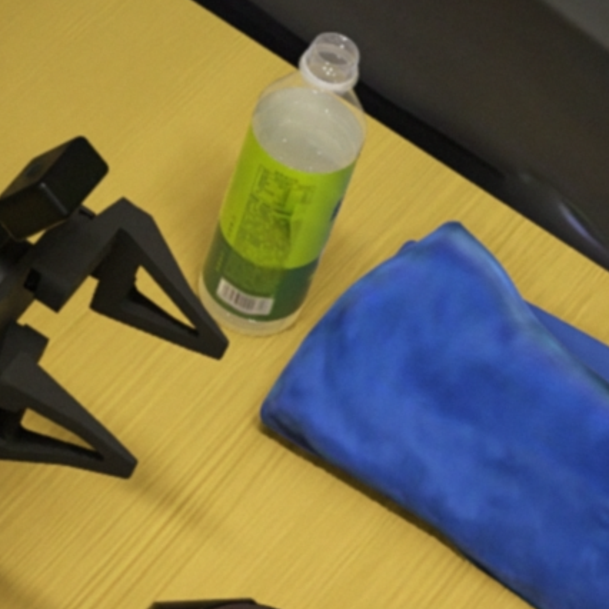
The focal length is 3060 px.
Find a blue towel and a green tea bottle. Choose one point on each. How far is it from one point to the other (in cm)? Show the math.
Blue towel: pixel (586, 541), depth: about 171.6 cm
Green tea bottle: pixel (310, 187), depth: about 168.1 cm
Gap across the image: about 24.9 cm
Depth gap = 171.6 - 168.1 = 3.5 cm
Distance = sqrt(gap across the image^2 + depth gap^2) = sqrt(24.9^2 + 3.5^2) = 25.1 cm
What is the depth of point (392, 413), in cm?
171.8
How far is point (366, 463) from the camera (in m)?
1.71
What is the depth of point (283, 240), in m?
1.72
